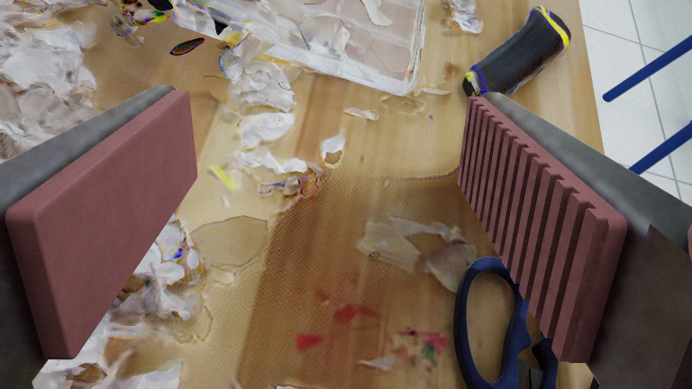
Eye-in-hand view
Prompt: If the end effector wanted to touch the crumpled scraps at (x=467, y=13), how should it shift along each of its own axes?
Response: Right 0.099 m / up 0.004 m / forward 0.285 m.

Prompt: If the end effector wanted to touch the spot at (x=120, y=382), how should it shift along each of its own axes?
Response: Left 0.086 m / down 0.118 m / forward 0.047 m.

Prompt: If the end effector wanted to touch the spot at (x=241, y=132), how should it shift along each of its own axes?
Response: Left 0.051 m / down 0.049 m / forward 0.159 m.

Prompt: If the end effector wanted to touch the spot at (x=22, y=14), how should it shift along each of its own axes?
Response: Left 0.173 m / up 0.011 m / forward 0.189 m.

